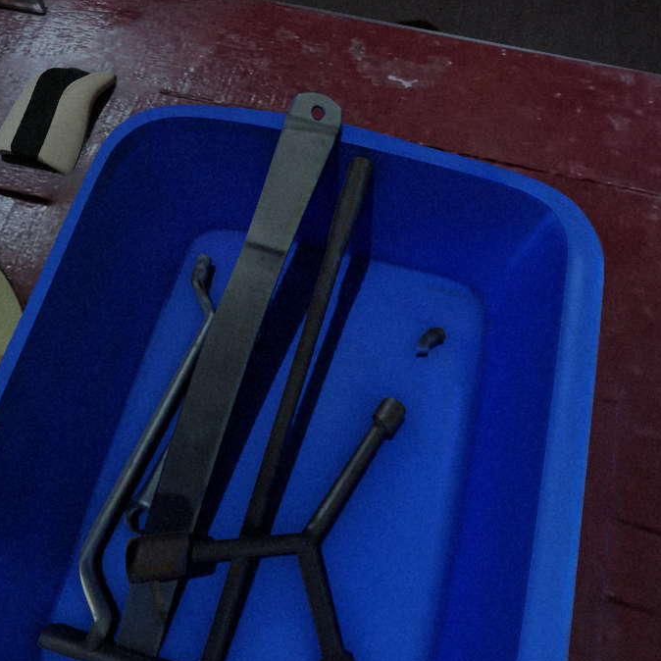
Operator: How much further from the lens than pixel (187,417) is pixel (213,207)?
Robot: about 72 mm
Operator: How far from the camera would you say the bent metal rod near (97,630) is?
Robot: about 190 mm
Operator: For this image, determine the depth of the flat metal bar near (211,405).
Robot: about 212 mm
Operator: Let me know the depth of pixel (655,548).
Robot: about 252 mm
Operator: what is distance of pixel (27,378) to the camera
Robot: about 179 mm
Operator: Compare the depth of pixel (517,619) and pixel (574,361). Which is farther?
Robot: pixel (574,361)
